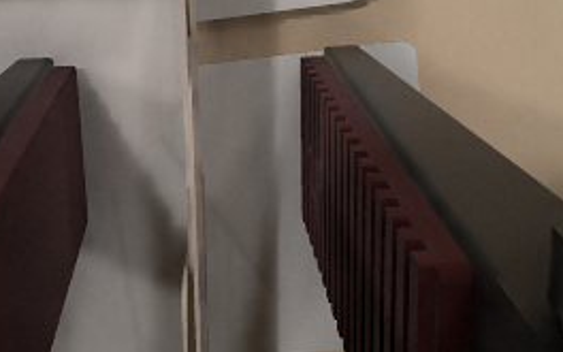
The surface at x=536, y=190 is at a depth of 7 centimeters.
The surface at x=13, y=261 lies at roughly 8 centimeters from the camera.
The depth of the surface at x=229, y=77 is 13 centimeters.
The surface at x=167, y=158 appears at a camera distance of 13 centimeters.
